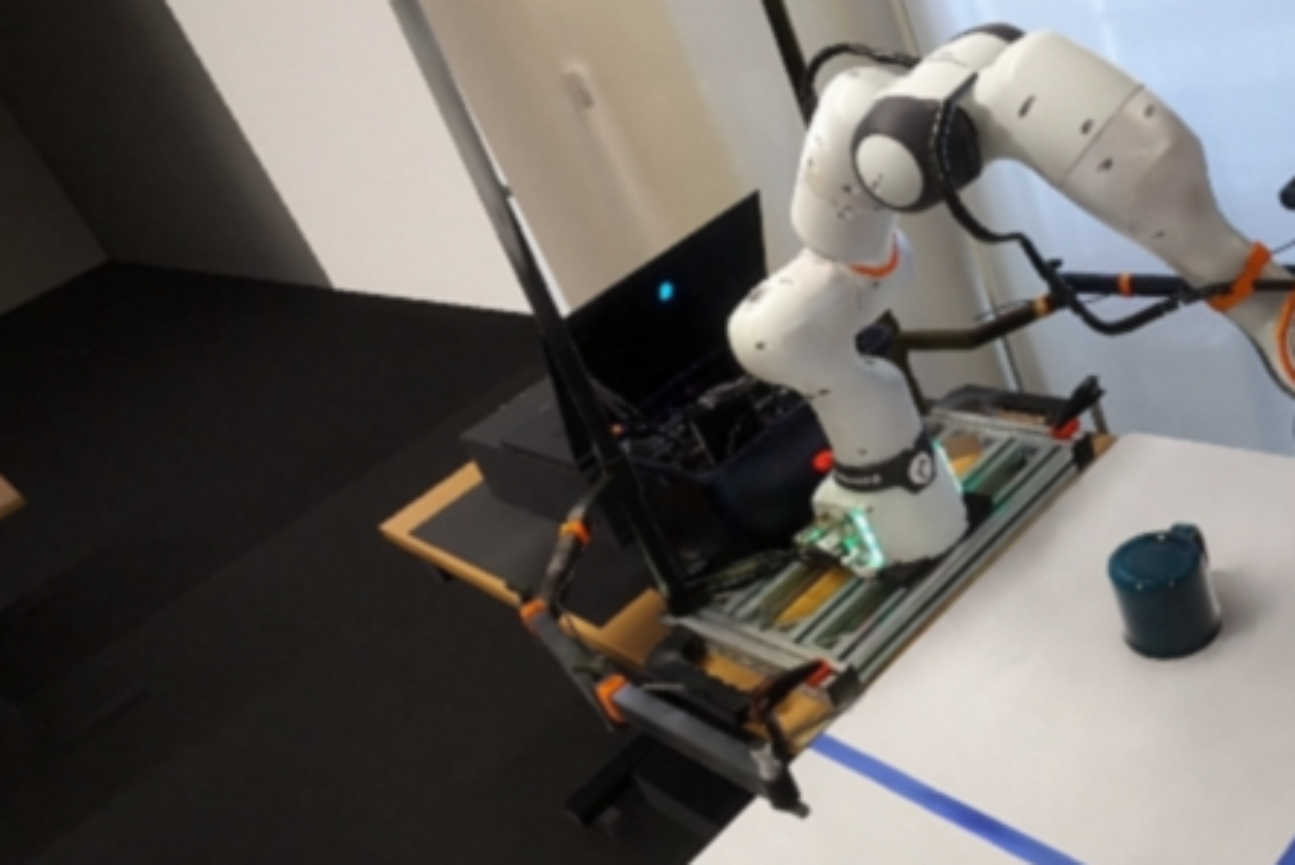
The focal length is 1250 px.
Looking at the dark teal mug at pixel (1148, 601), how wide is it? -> 0.09 m.
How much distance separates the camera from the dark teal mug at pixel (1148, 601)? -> 1.24 m.
